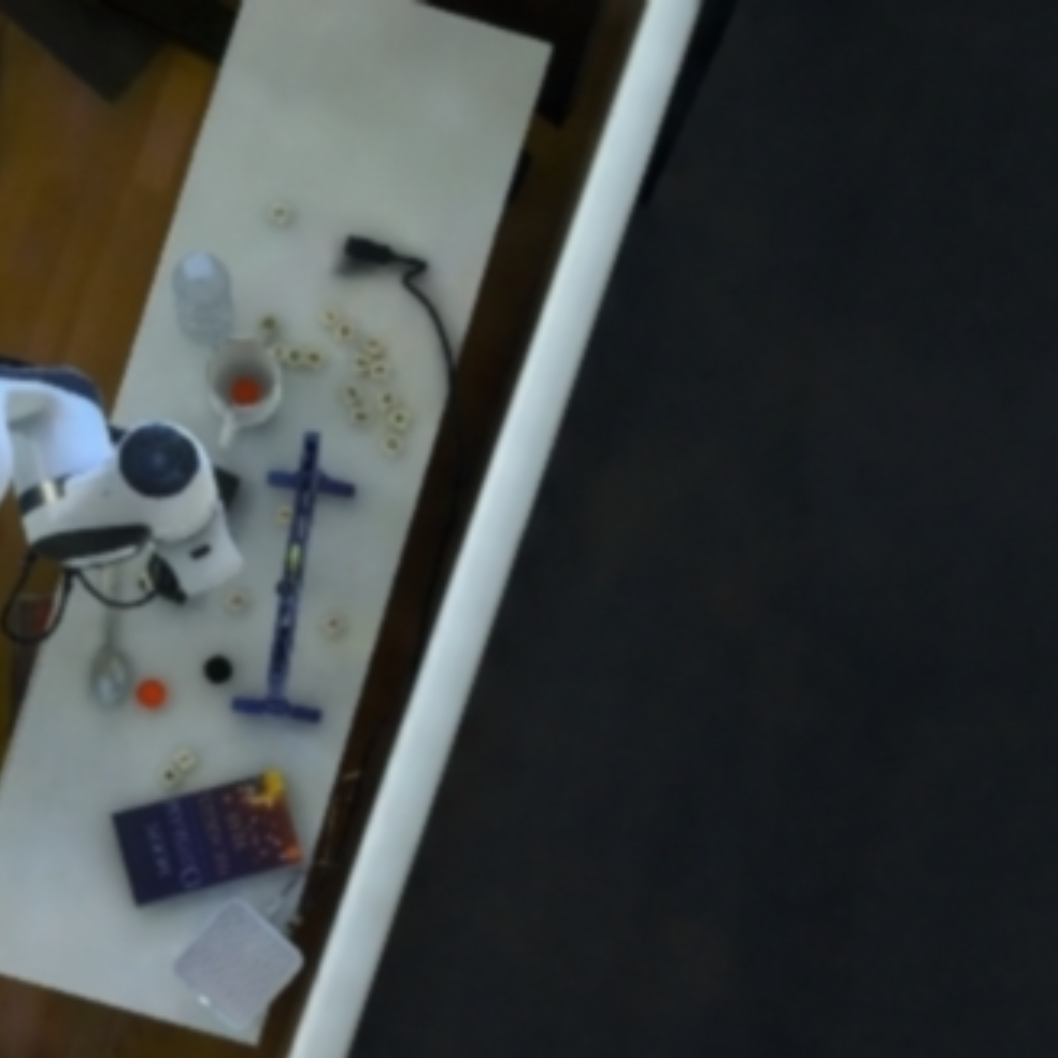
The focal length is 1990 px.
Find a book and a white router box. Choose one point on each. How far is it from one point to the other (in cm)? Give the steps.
Book: pixel (175, 833), depth ≈ 219.8 cm
White router box: pixel (249, 949), depth ≈ 202.0 cm
Difference in the image plane ≈ 15.1 cm
Depth difference = 219.8 − 202.0 = 17.8 cm
Distance = √(difference in the image plane² + depth difference²) = √(15.1² + 17.8²) = 23.3 cm
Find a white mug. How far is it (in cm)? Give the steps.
Location: (243, 362)
Edge pixels: (243, 335), (243, 424)
Span in the image = 424 − 335 = 89 px
Actual span ≈ 9.8 cm
Distance from the camera = focal length × actual span / span in the image = 1990 × 9.8 / 89 = 219.1 cm
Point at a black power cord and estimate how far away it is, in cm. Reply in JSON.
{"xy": [379, 256], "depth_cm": 228.4}
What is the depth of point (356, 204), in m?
2.305
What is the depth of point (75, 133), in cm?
290.8
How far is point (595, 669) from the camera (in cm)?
291.3
